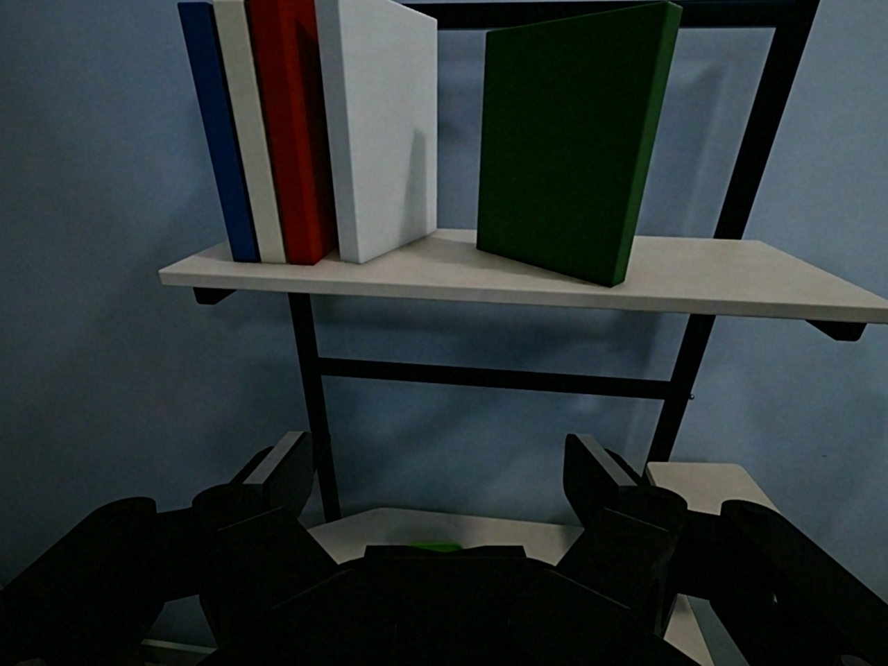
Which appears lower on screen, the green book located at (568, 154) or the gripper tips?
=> the gripper tips
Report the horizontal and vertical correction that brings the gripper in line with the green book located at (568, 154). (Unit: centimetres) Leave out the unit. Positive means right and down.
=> 10.1, -14.9
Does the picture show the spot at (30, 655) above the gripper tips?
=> no
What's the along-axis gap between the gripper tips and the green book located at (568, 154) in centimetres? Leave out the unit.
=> 19.4
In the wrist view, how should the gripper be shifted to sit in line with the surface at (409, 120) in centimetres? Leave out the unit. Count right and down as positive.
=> -2.3, -19.9
